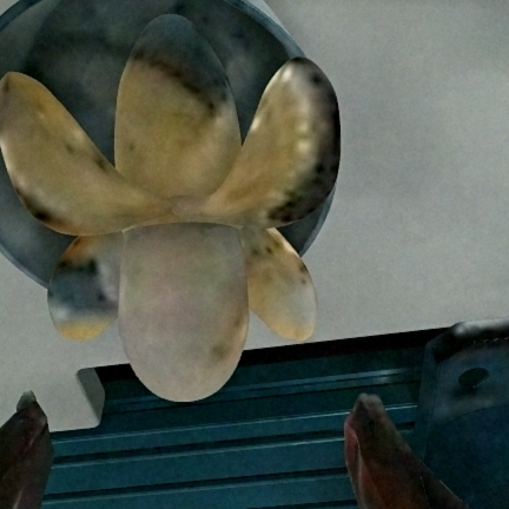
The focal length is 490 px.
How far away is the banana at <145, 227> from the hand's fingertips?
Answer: 5.0 centimeters
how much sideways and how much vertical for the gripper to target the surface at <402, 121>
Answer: 7.6 centimeters to the right / 4.5 centimeters up
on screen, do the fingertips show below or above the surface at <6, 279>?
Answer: below
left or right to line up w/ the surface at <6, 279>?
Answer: left
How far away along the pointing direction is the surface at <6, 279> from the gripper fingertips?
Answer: 11.9 centimeters
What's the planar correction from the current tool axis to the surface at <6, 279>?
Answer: 9.7 centimeters to the left / 3.2 centimeters down
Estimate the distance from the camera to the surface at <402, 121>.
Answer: 19.1 centimeters
